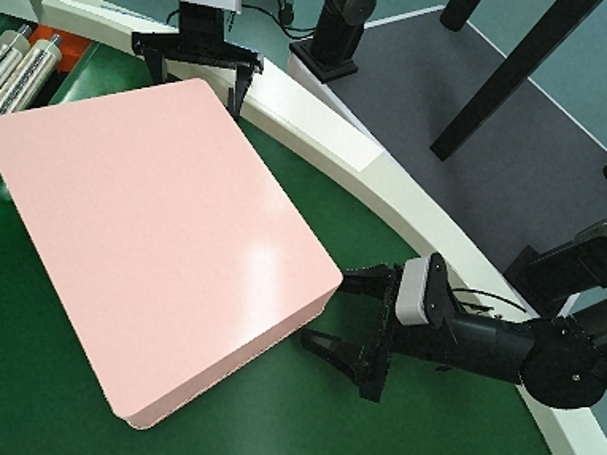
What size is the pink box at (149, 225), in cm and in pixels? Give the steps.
Physical span: about 30.2 cm
Endpoints: (68, 103), (242, 365)
Apparent span = sqrt((242 - 68)^2 + (365 - 103)^2) = 315 px
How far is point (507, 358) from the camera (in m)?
0.29
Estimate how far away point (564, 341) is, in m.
0.28
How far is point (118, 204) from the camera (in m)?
0.29
